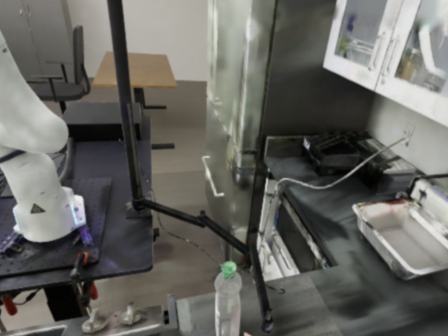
Operator: how far away is the plastic bottle @ (224, 324) from the camera in this shot
Use centimetres.
Robot: 65.2 cm
Operator: How wide is the metal tray @ (409, 247)? Use centimetres.
Robot: 32.9 cm
Operator: Tell me the distance from the viewpoint to the metal tray @ (409, 247). Use centimetres.
Robot: 105.7 cm
